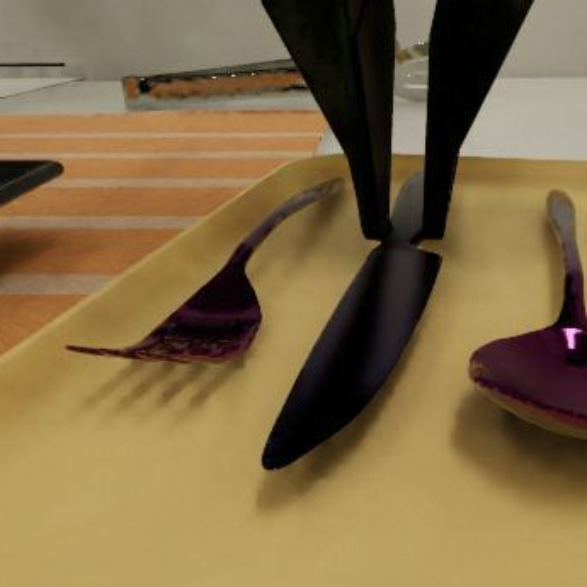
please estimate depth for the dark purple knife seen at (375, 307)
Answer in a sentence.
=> In this image, the depth of the dark purple knife seen at (375, 307) is roughly 0.173 metres.
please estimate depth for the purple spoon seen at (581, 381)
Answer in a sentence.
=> In this image, the depth of the purple spoon seen at (581, 381) is roughly 0.154 metres.
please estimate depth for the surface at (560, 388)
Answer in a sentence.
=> In this image, the depth of the surface at (560, 388) is roughly 0.151 metres.
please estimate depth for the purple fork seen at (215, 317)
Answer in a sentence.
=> In this image, the depth of the purple fork seen at (215, 317) is roughly 0.188 metres.
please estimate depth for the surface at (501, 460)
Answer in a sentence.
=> In this image, the depth of the surface at (501, 460) is roughly 0.132 metres.
